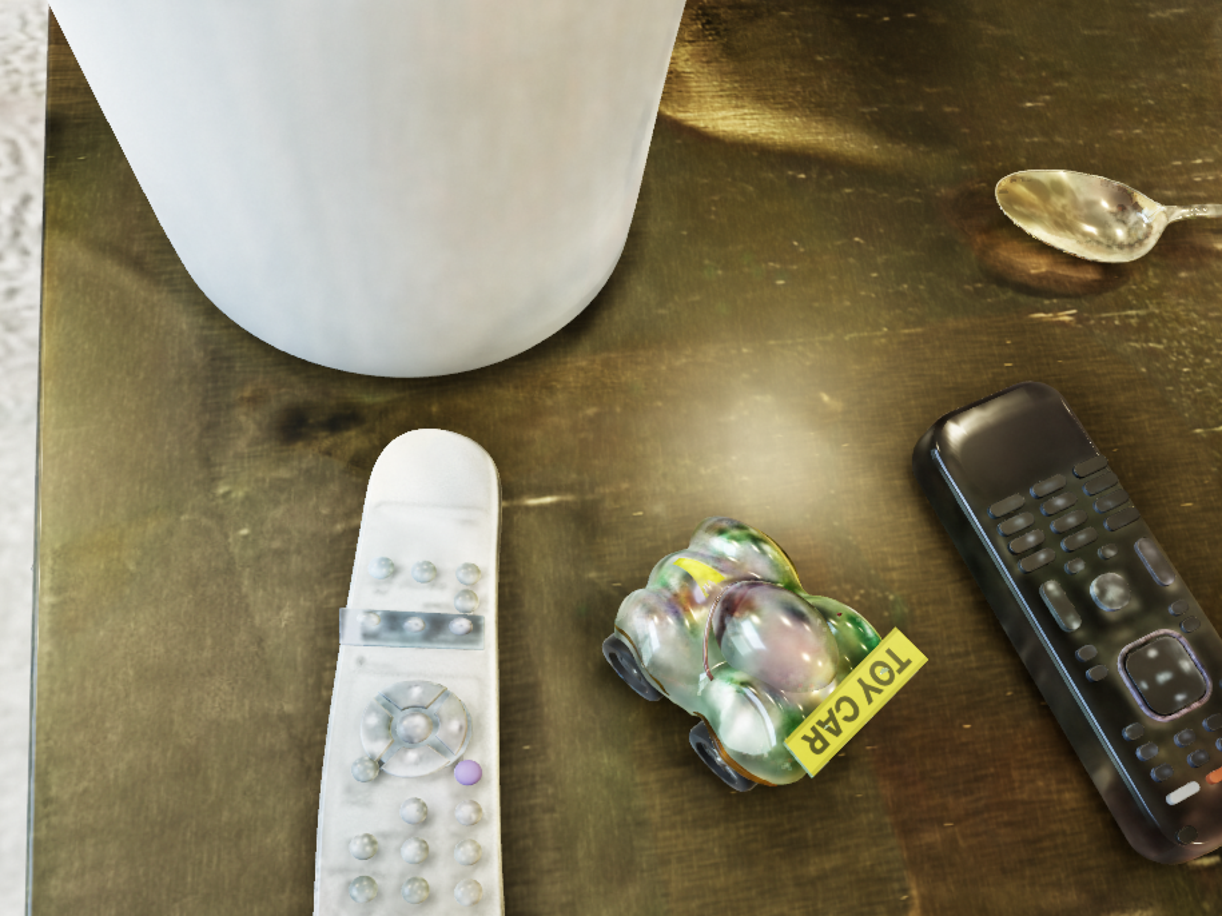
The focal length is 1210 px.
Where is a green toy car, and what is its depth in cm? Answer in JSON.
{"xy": [711, 601], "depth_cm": 33.9}
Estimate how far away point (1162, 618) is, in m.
0.38
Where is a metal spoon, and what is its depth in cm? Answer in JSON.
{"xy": [1082, 203], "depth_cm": 46.9}
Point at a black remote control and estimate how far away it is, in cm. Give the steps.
Position in the image: (1183, 753)
Endpoints: (1024, 664), (1179, 574)
Apparent size = sqrt((1179 - 1024)^2 + (664 - 574)^2) = 179 px
True size: about 5.8 cm
Distance = focal length * true size / apparent size = 1210 * 5.8 / 179 = 39.2 cm
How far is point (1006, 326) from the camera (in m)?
0.45
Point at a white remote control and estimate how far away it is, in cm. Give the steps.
Position in the image: (412, 644)
Endpoints: (328, 727), (499, 727)
Apparent size = 499 - 328 = 171 px
True size: about 4.5 cm
Distance = focal length * true size / apparent size = 1210 * 4.5 / 171 = 31.8 cm
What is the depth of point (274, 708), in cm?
34.4
